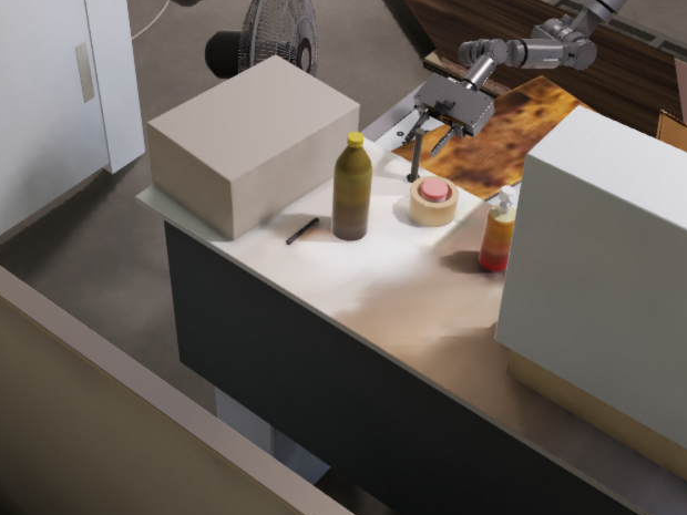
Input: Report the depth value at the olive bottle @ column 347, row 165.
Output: 2.2 m.
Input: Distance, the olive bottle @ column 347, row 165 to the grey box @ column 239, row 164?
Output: 0.2 m.
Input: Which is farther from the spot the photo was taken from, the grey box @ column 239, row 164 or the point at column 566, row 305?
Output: The grey box @ column 239, row 164.
